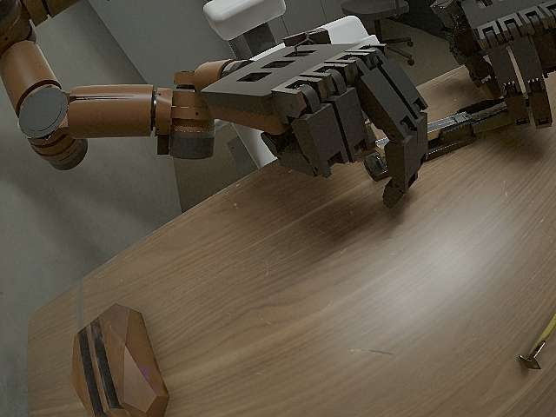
Query: Does the camera see the tape measure at x=543, y=340 from a shorter distance than the spot at x=506, y=31?
Result: yes
Query: Taking depth into account, what's the distance between the tape measure at x=543, y=340 and the spot at x=457, y=81?
Result: 39.5 centimetres
Query: Find the distance between the spot at x=165, y=248 and the camera.
Result: 36.2 centimetres
Query: Who's farther from the camera here, the spot at x=407, y=173 or the spot at x=457, y=81?
Result: the spot at x=457, y=81
Query: what depth is the spot at x=334, y=47 at
Result: 23.4 centimetres
